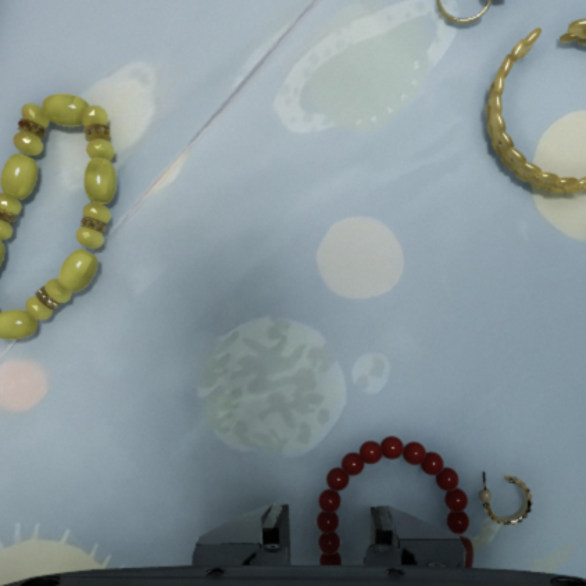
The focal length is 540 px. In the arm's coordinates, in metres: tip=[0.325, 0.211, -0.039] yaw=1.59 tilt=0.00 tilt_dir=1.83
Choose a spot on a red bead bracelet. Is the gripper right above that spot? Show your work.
Red bead bracelet: pixel (328, 536)
Spot straight below the gripper: (331, 529)
Offset right in the picture ≈ -0.002 m
Offset up in the picture ≈ -0.003 m
Picture right, in the arm's axes = (cos(yaw), sin(yaw)) = (cos(1.59), sin(1.59)) = (-0.019, 1.000)
Picture up, in the arm's axes = (-sin(yaw), cos(yaw)) = (-1.000, -0.019)
Move = offset right · picture right + offset up · picture up = -0.002 · (-0.019, 1.000) + (-0.003) · (-1.000, -0.019) = (0.003, -0.002) m
Goal = tip + move = (0.325, 0.211) + (0.003, -0.002) = (0.328, 0.209) m
Distance to move = √(0.003² + (-0.002)²) = 0.004 m
Lined up (within 0.02 m)? 0.004 < 0.02, so yes
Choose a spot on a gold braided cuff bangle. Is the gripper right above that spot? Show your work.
Gold braided cuff bangle: pixel (506, 150)
Spot straight below the gripper: (331, 529)
Offset right in the picture ≈ 0.058 m
Offset up in the picture ≈ 0.129 m
Picture right, in the arm's axes = (cos(yaw), sin(yaw)) = (cos(1.59), sin(1.59)) = (-0.019, 1.000)
Picture up, in the arm's axes = (-sin(yaw), cos(yaw)) = (-1.000, -0.019)
Move = offset right · picture right + offset up · picture up = 0.058 · (-0.019, 1.000) + 0.129 · (-1.000, -0.019) = (-0.130, 0.056) m
Goal = tip + move = (0.325, 0.211) + (-0.130, 0.056) = (0.195, 0.267) m
Distance to move = √((-0.130)² + 0.056²) = 0.142 m
Lined up (within 0.02 m)? 0.142 ≥ 0.02, so no
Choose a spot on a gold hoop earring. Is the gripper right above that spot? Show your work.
Gold hoop earring: pixel (485, 493)
Spot straight below the gripper: (331, 529)
Offset right in the picture ≈ 0.053 m
Offset up in the picture ≈ 0.011 m
Picture right, in the arm's axes = (cos(yaw), sin(yaw)) = (cos(1.59), sin(1.59)) = (-0.019, 1.000)
Picture up, in the arm's axes = (-sin(yaw), cos(yaw)) = (-1.000, -0.019)
Move = offset right · picture right + offset up · picture up = 0.053 · (-0.019, 1.000) + 0.011 · (-1.000, -0.019) = (-0.012, 0.053) m
Goal = tip + move = (0.325, 0.211) + (-0.012, 0.053) = (0.313, 0.264) m
Distance to move = √((-0.012)² + 0.053²) = 0.054 m
Lined up (within 0.02 m)? 0.054 ≥ 0.02, so no
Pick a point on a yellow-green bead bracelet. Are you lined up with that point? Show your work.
Yellow-green bead bracelet: pixel (6, 203)
Spot straight below the gripper: (331, 529)
Offset right in the picture ≈ -0.111 m
Offset up in the picture ≈ 0.110 m
Picture right, in the arm's axes = (cos(yaw), sin(yaw)) = (cos(1.59), sin(1.59)) = (-0.019, 1.000)
Picture up, in the arm's axes = (-sin(yaw), cos(yaw)) = (-1.000, -0.019)
Move = offset right · picture right + offset up · picture up = -0.111 · (-0.019, 1.000) + 0.110 · (-1.000, -0.019) = (-0.108, -0.113) m
Goal = tip + move = (0.325, 0.211) + (-0.108, -0.113) = (0.217, 0.098) m
Distance to move = √((-0.108)² + (-0.113)²) = 0.156 m
Lined up (within 0.02 m)? 0.156 ≥ 0.02, so no
